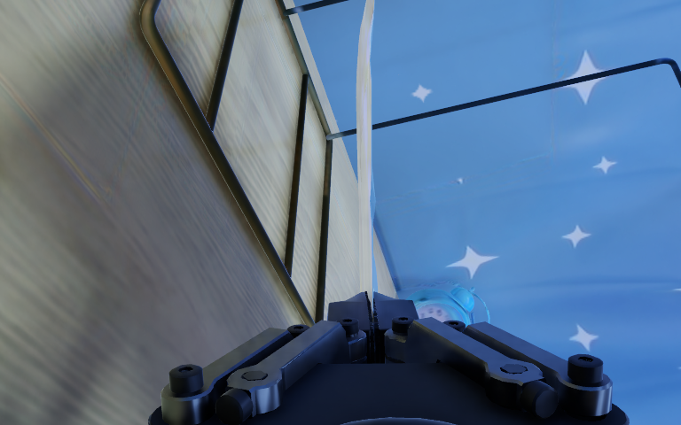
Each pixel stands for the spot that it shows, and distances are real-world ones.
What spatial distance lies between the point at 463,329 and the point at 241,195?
0.200m

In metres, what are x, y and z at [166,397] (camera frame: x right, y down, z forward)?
(-0.033, 0.035, 0.121)

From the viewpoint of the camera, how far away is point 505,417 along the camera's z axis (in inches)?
4.84

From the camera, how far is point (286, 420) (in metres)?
0.123

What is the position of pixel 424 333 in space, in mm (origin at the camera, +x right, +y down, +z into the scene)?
(20, 29, 154)

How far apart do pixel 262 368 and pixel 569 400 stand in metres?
0.061

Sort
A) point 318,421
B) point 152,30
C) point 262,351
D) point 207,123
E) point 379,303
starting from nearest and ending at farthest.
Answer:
point 318,421 → point 262,351 → point 379,303 → point 152,30 → point 207,123

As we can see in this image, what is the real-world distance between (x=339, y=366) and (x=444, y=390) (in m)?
0.026

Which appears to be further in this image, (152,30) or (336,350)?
(152,30)

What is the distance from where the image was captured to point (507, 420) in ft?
0.400

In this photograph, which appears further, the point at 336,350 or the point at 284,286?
the point at 284,286

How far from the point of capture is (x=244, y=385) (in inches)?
4.90

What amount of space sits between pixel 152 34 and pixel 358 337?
0.170 meters

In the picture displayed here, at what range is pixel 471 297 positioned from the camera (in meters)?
0.834

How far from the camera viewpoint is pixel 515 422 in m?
0.121

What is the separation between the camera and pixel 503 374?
12.6 cm

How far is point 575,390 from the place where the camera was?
0.394 ft
